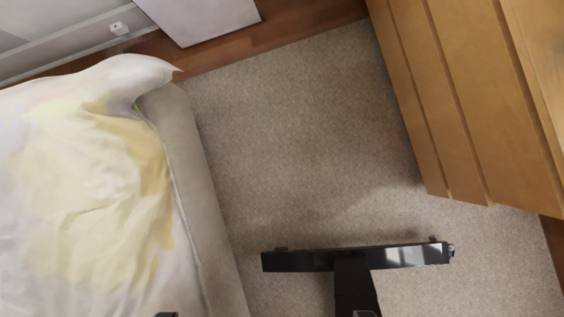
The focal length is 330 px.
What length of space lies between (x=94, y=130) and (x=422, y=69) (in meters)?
0.793

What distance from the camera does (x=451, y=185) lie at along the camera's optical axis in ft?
2.937

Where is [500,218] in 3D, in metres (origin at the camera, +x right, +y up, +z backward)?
(0.740, -0.204, -1.149)

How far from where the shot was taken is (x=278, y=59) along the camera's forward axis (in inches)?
48.93

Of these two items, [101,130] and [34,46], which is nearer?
[101,130]

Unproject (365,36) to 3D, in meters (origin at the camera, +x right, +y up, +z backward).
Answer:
(0.300, 0.440, -1.208)

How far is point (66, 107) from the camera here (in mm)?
643

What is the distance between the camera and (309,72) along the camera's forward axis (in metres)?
1.229

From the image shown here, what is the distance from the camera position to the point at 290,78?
48.69 inches

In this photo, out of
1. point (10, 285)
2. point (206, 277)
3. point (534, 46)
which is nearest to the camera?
point (534, 46)

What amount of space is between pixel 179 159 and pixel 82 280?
40.9 cm

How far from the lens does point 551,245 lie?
1137mm

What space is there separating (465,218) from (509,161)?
647mm

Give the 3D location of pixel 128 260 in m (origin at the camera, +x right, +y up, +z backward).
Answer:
(-0.332, -0.222, -0.683)

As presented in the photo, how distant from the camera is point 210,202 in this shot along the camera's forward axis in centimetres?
108.4

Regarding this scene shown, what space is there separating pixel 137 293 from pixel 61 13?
993mm

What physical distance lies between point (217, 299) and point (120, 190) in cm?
43.9

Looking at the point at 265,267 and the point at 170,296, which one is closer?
the point at 170,296

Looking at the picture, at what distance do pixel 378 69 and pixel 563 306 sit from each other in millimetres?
1000

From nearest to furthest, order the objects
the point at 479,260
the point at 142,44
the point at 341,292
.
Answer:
the point at 341,292
the point at 479,260
the point at 142,44

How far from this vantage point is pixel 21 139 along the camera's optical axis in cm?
60.4

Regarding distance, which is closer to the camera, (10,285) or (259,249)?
(10,285)

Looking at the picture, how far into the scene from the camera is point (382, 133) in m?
1.196
